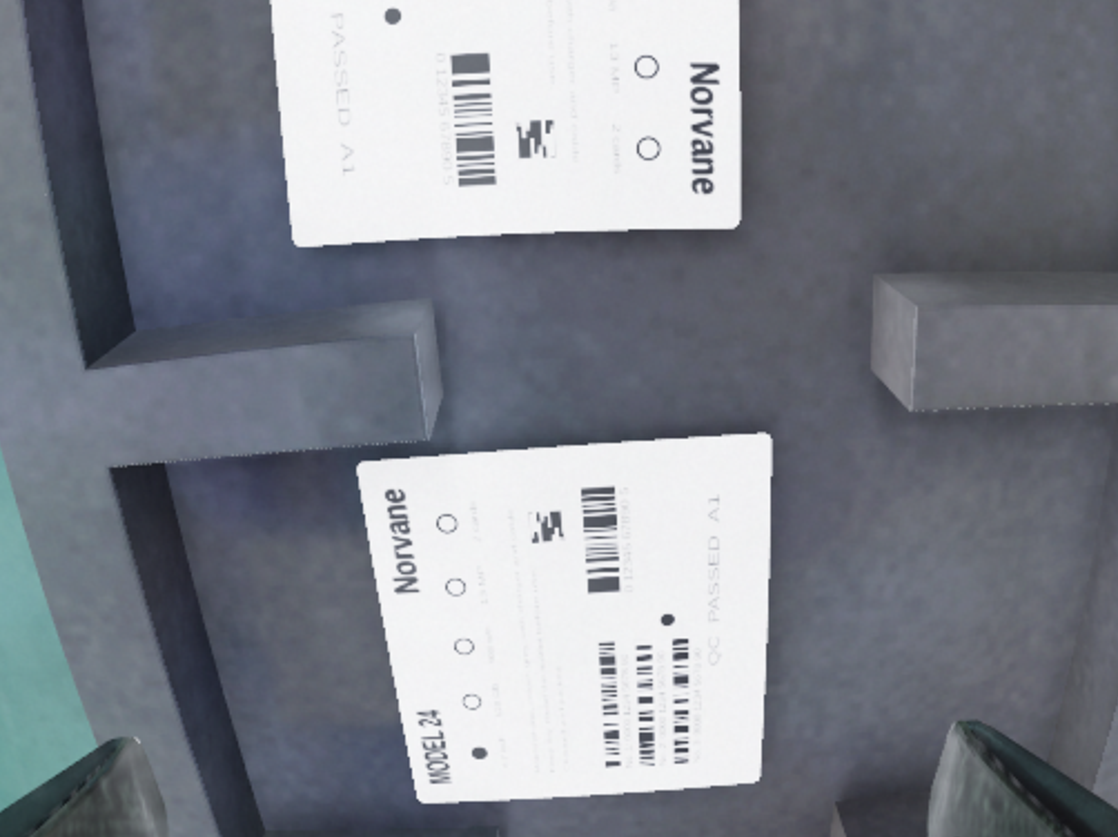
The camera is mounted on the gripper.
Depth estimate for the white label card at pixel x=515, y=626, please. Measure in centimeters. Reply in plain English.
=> Relative to the camera, the white label card at pixel x=515, y=626 sits at a depth of 19 cm.
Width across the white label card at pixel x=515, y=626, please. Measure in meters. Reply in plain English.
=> A grasp on the white label card at pixel x=515, y=626 requires a jaw opening of about 0.07 m.
